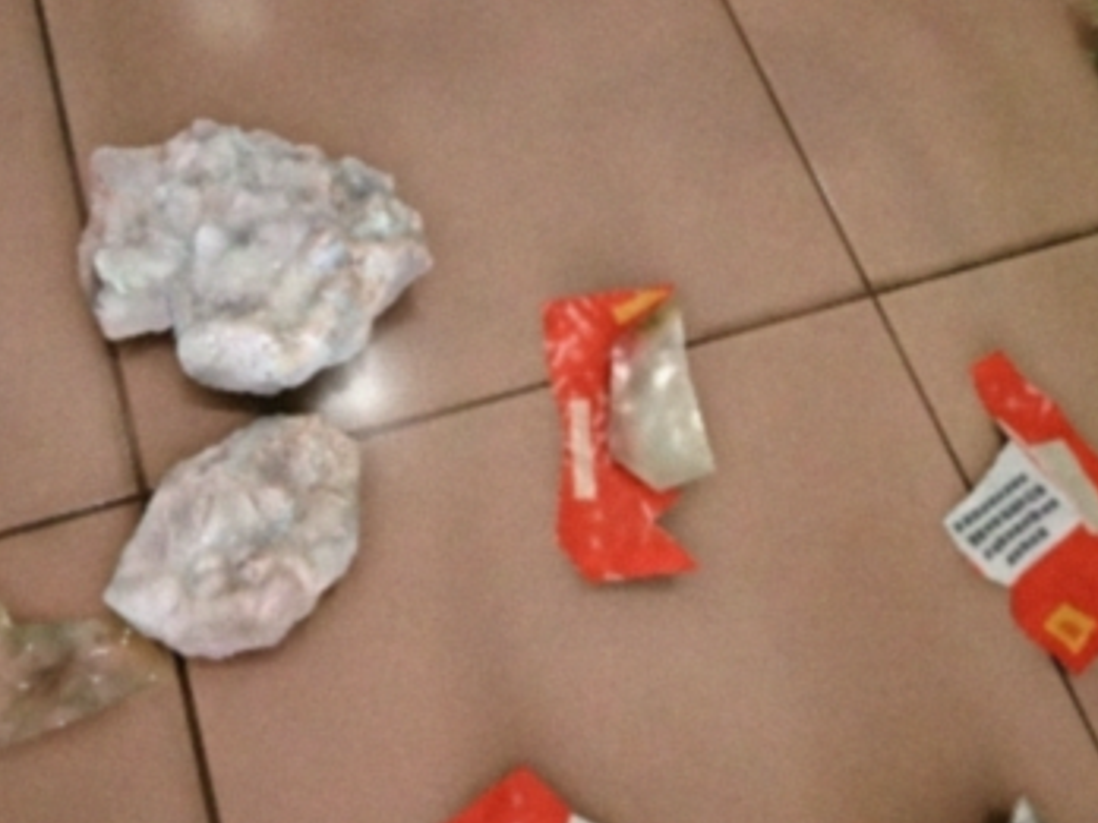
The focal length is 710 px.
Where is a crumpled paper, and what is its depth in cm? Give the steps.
Position in the image: (263, 215)
Opposite edges: (85, 233), (406, 286)
Size in pixels = √((406 - 85)² + (286 - 233)²) = 325 px
True size ≈ 10.1 cm
Depth = focal length · true size / size in pixels = 710 · 10.1 / 325 = 22.1 cm
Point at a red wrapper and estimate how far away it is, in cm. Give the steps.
Position in the image: (607, 490)
Opposite edges: (622, 290), (640, 576)
Size in pixels = √((640 - 622)² + (576 - 290)²) = 287 px
True size ≈ 10.5 cm
Depth = focal length · true size / size in pixels = 710 · 10.5 / 287 = 26.0 cm
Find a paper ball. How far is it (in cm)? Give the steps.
Position in the image: (212, 597)
Opposite edges: (183, 655), (314, 413)
Size in pixels = √((314 - 183)² + (655 - 413)²) = 275 px
True size ≈ 7.6 cm
Depth = focal length · true size / size in pixels = 710 · 7.6 / 275 = 19.6 cm
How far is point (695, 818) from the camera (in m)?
0.23
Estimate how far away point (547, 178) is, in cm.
29.0
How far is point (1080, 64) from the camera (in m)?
0.39
